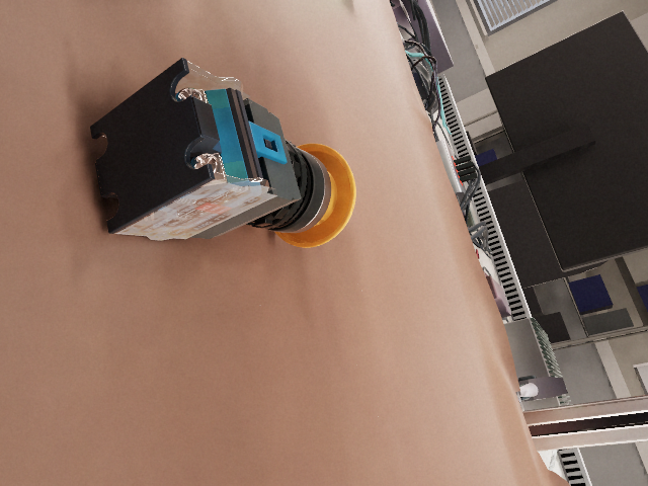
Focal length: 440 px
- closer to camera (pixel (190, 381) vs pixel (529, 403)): pixel (190, 381)
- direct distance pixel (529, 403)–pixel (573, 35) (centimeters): 104.4
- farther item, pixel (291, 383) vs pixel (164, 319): pixel (291, 383)
